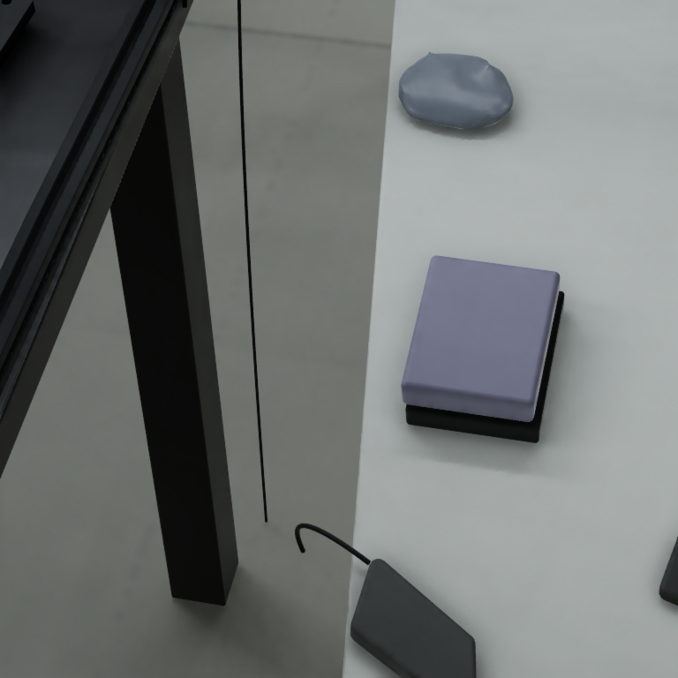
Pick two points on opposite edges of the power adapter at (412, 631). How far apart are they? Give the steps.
True size ≈ 3.5 cm
Edges: (384, 664), (436, 605)
Size in pixels = √((436 − 384)² + (664 − 605)²) = 79 px
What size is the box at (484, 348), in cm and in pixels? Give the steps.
True size ≈ 7.0 cm
Edges: (413, 335), (553, 361)
Size in pixels = √((553 − 413)² + (361 − 335)²) = 142 px
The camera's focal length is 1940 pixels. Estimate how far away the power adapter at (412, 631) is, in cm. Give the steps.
Distance from the camera = focal length × true size / size in pixels = 1940 × 3.5 / 79 = 85.9 cm
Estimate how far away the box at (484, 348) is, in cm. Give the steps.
Distance from the camera = focal length × true size / size in pixels = 1940 × 7.0 / 142 = 95.6 cm
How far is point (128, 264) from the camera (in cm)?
142.0
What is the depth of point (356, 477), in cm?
182.1
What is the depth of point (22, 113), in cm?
106.9
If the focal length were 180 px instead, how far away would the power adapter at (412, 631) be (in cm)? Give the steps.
Distance from the camera = focal length × true size / size in pixels = 180 × 3.5 / 79 = 8.0 cm
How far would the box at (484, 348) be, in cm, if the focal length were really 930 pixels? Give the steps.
Distance from the camera = focal length × true size / size in pixels = 930 × 7.0 / 142 = 45.8 cm
